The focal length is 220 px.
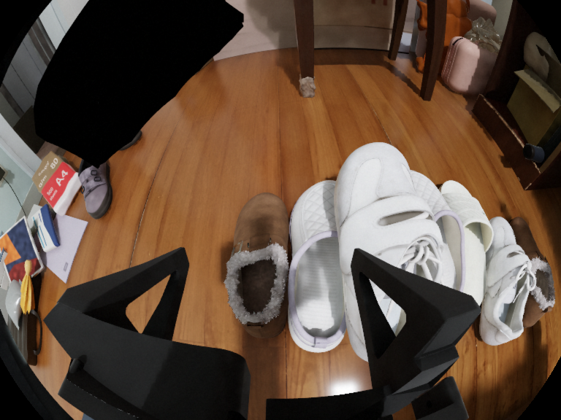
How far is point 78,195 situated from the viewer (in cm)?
54.0

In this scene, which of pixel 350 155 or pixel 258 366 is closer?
pixel 350 155

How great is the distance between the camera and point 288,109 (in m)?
0.566

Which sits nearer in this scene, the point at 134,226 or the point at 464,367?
the point at 464,367

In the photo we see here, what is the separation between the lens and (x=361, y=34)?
0.718 m

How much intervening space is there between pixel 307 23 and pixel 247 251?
52.5 centimetres

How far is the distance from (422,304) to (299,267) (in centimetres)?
25.2

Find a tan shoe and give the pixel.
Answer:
(264, 296)

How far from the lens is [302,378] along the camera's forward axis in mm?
256

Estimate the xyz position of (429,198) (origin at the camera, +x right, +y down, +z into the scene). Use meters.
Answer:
(0.229, -0.017, 0.282)

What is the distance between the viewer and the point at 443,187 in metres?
0.349

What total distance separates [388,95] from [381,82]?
94 millimetres

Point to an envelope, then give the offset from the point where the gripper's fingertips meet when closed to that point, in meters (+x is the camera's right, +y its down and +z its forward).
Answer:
[68, 246], offset (-0.636, 0.084, 0.308)

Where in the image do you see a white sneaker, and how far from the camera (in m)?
(513, 264), 0.195 m

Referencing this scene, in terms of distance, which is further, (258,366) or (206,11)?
(258,366)

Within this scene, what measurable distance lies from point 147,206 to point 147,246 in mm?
108

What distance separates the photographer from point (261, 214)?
34.0 cm

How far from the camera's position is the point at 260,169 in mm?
462

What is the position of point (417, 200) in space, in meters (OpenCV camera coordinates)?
(0.125, -0.009, 0.172)

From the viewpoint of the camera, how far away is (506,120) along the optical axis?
36.9 centimetres
